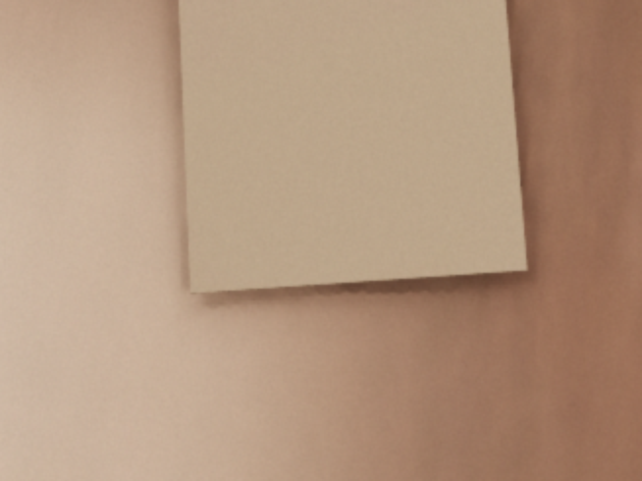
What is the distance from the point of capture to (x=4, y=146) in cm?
36.2

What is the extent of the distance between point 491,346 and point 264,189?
3.3cm

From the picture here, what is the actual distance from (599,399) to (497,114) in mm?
37

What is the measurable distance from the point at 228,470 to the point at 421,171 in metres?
0.043

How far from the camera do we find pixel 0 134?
362 mm

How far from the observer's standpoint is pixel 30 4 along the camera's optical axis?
0.368 metres

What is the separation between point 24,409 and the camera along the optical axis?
13.81 inches

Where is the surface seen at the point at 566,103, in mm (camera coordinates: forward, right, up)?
(359, 30, 17)

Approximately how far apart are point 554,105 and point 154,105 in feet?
0.160

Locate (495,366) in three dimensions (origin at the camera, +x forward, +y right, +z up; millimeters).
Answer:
(349, 21, -15)

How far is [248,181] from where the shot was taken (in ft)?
1.167

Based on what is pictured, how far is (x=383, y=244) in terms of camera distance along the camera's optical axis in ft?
1.155

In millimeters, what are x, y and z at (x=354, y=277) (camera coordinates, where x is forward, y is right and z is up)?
(351, 4, -4)

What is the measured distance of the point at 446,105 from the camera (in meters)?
0.357

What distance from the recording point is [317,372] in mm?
350

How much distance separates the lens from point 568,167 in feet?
1.170
